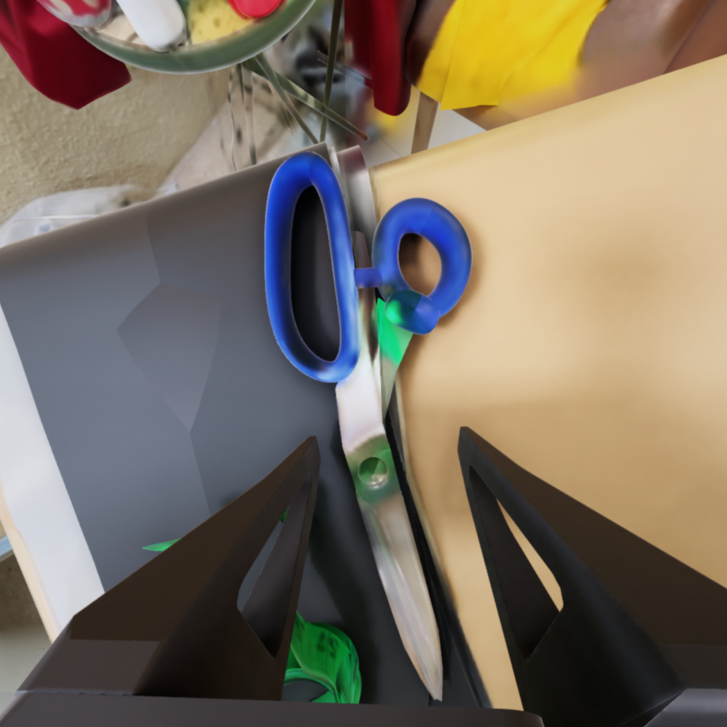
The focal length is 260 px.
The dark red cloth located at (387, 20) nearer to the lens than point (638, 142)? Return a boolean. false
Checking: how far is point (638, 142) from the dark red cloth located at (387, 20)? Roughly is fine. 54 cm
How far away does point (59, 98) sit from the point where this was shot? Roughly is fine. 45 cm
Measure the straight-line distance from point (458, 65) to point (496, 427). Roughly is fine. 66 cm
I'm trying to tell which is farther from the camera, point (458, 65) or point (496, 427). point (458, 65)
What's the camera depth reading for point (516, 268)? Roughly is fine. 12 cm
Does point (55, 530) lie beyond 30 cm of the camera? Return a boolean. false
